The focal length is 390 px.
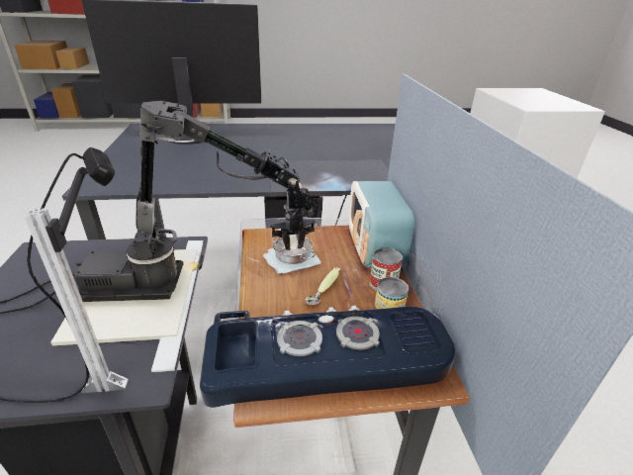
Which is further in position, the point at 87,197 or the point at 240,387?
the point at 87,197

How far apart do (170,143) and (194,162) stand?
23.2 cm

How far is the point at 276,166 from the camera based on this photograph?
80.3cm

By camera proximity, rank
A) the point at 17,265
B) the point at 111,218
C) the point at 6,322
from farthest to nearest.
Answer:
1. the point at 111,218
2. the point at 17,265
3. the point at 6,322

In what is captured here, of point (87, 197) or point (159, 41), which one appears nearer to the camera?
point (87, 197)

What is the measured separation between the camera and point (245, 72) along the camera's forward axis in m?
1.539

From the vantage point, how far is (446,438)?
4.363ft

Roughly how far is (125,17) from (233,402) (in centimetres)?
139.1

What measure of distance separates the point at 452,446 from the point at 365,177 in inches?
37.14

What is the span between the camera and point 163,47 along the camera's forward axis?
145.5cm

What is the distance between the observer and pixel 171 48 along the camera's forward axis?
1.462 meters

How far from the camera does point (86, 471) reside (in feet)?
3.026

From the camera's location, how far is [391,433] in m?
1.338

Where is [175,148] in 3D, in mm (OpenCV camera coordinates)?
(-540, -339, 1508)

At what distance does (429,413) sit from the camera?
0.768 m

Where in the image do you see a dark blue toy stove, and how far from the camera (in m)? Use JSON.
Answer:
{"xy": [399, 346], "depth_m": 0.717}

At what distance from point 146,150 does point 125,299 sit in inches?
12.90

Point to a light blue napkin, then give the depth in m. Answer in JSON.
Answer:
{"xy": [272, 259], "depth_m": 0.999}

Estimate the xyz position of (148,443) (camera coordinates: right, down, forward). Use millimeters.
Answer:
(-407, 500, 955)

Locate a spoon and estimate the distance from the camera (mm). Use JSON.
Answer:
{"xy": [316, 297], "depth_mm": 881}
